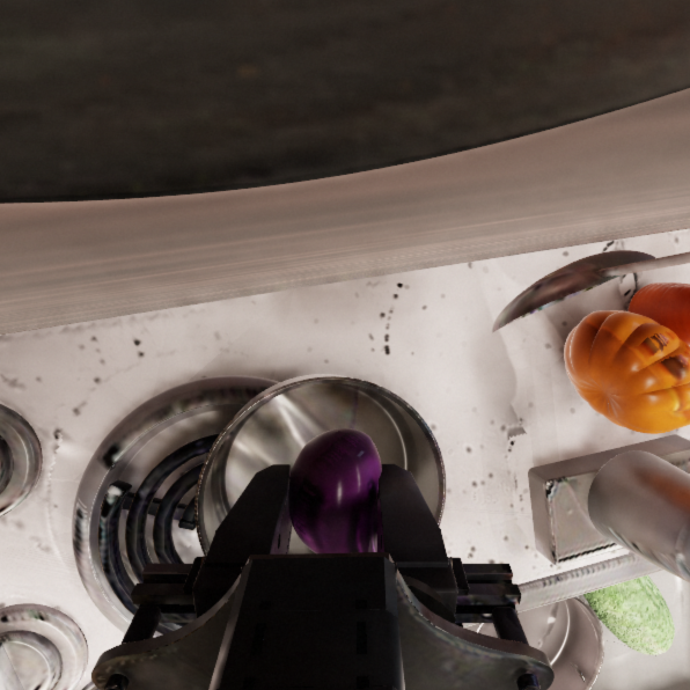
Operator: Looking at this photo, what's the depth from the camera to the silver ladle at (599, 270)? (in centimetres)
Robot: approx. 13.1 cm
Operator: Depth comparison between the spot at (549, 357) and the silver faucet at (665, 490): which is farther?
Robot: the spot at (549, 357)
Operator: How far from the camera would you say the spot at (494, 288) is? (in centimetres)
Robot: approx. 21.9 cm
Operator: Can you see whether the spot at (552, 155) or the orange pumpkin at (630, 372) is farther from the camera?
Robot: the orange pumpkin at (630, 372)
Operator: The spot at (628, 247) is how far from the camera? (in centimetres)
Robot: approx. 22.7 cm
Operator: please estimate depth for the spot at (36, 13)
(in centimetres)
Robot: approx. 12.1 cm
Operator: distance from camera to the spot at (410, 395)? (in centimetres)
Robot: approx. 21.8 cm
